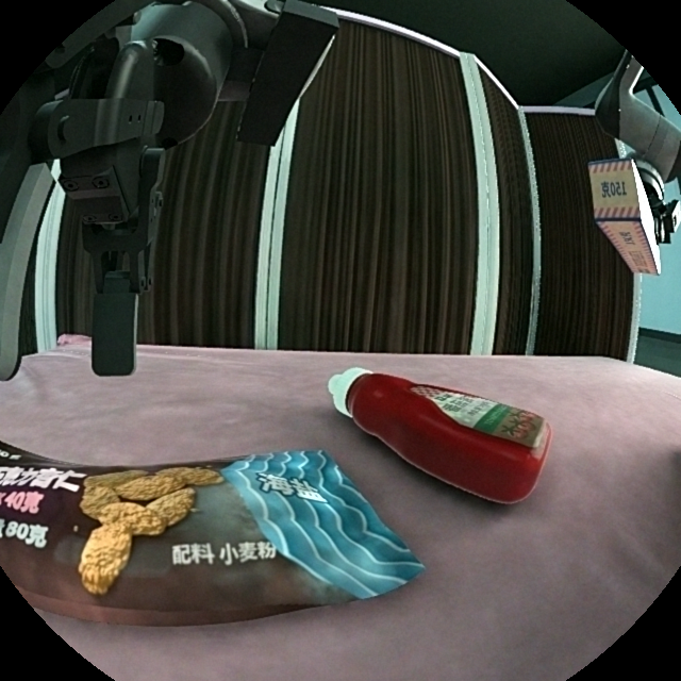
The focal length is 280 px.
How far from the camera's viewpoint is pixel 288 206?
1.604 feet

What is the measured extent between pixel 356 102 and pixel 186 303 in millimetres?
595

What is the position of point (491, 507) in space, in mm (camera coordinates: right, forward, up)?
(78, 113, -86)

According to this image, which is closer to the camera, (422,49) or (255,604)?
(255,604)

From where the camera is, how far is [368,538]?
0.282ft

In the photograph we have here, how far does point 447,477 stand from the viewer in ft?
0.413

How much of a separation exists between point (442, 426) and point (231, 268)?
0.470 m

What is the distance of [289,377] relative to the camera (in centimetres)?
33.6

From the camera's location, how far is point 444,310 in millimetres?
627

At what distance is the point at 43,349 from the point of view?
0.561 m

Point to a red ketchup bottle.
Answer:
(471,437)

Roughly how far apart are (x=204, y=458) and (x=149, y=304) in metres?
0.529

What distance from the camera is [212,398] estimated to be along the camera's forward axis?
24.6 cm

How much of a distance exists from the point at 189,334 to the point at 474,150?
832 mm

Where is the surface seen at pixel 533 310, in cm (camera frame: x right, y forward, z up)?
(65.9, 80.0, 10.4)

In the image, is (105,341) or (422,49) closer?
(105,341)

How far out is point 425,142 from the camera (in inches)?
21.72

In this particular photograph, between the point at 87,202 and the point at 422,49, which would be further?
the point at 422,49
